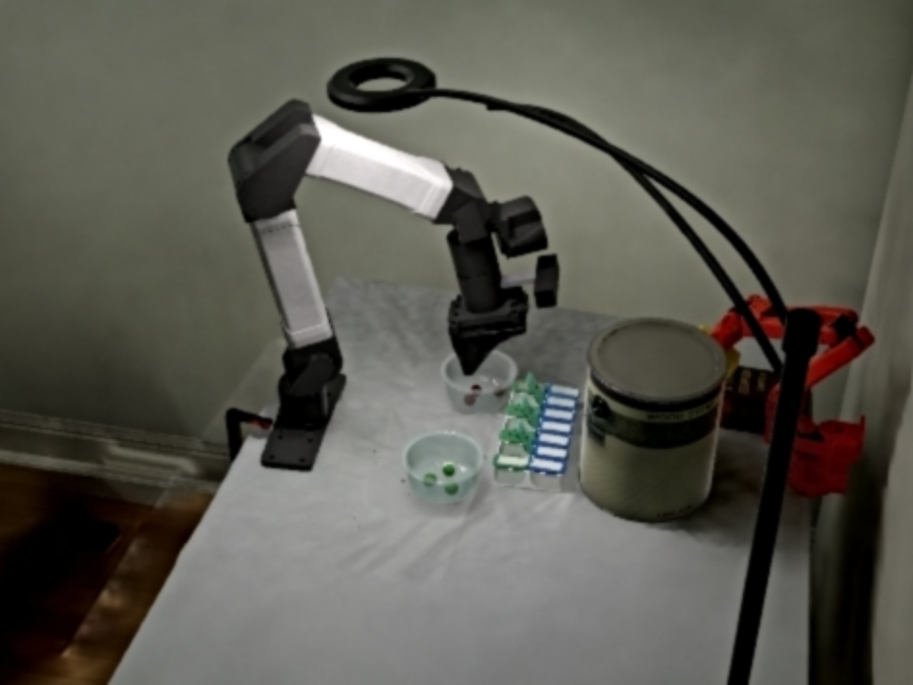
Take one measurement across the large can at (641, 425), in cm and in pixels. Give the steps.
Physical size ≈ 16.2 cm
Opposite edges: (584, 419), (717, 433)
Size in pixels = sqrt((717 - 584)^2 + (433 - 419)^2) = 134 px
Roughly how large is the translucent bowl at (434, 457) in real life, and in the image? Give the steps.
Physical size ≈ 10.2 cm
Opposite edges: (408, 478), (483, 453)
Size in pixels = sqrt((483 - 408)^2 + (478 - 453)^2) = 79 px
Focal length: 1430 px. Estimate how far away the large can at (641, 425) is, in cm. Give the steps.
Distance from the camera = focal length * physical size / size in pixels = 1430 * 16.2 / 134 = 172.9 cm
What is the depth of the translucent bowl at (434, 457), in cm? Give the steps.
Distance from the camera = focal length * physical size / size in pixels = 1430 * 10.2 / 79 = 184.6 cm
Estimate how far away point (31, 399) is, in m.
2.87
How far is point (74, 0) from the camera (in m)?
2.32
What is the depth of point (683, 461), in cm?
171.9
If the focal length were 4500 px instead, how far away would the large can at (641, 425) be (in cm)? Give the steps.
Distance from the camera = focal length * physical size / size in pixels = 4500 * 16.2 / 134 = 544.0 cm
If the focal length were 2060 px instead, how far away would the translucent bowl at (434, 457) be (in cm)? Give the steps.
Distance from the camera = focal length * physical size / size in pixels = 2060 * 10.2 / 79 = 266.0 cm
